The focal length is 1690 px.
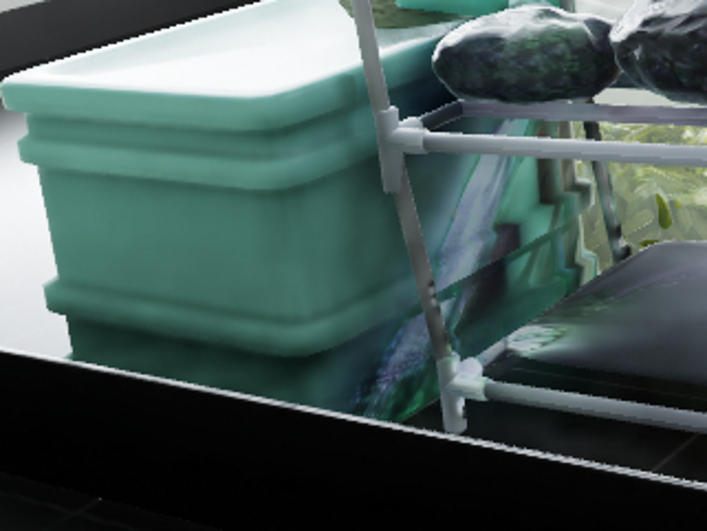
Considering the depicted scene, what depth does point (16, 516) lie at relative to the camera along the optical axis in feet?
3.86

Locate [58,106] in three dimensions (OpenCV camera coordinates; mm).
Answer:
(-214, -115, 1229)

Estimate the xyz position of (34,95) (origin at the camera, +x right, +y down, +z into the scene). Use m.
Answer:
(-0.234, -0.125, 1.242)

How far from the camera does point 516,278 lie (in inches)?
53.08

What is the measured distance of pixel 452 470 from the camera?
0.96 m

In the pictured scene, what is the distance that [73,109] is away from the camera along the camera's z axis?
1219 millimetres

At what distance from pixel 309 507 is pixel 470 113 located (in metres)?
0.33

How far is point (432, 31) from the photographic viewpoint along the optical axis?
129.6 centimetres

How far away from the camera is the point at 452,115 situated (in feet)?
3.95

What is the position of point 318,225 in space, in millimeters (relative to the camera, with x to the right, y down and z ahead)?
(-24, -27, 1158)

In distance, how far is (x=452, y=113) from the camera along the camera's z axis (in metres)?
1.20

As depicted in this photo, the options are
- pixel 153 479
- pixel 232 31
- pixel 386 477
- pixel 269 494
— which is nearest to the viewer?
pixel 386 477

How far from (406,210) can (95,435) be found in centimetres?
26.3

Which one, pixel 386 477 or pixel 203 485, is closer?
pixel 386 477

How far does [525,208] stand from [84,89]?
0.37 meters

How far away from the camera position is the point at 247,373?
1.21 metres

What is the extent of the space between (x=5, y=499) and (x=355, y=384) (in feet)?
0.86

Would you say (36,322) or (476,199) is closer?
(476,199)

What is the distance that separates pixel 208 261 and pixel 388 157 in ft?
0.50

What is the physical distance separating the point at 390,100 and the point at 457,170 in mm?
99

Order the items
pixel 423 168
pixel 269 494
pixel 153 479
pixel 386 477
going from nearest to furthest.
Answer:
pixel 386 477
pixel 269 494
pixel 153 479
pixel 423 168

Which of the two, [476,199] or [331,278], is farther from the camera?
[476,199]

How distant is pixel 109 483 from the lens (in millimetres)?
1173
